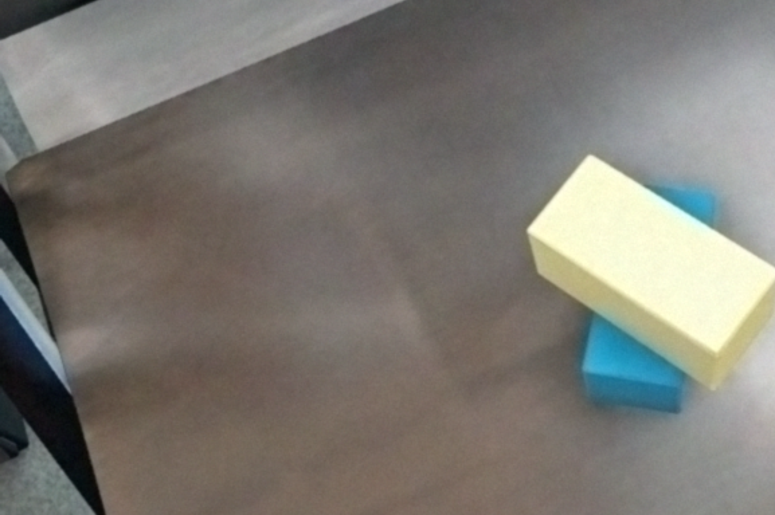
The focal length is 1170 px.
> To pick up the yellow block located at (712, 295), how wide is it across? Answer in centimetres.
Approximately 3.7 centimetres.
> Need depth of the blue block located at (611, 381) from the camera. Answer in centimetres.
Approximately 32.3 centimetres.
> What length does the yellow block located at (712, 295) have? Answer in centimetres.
Approximately 6.5 centimetres.
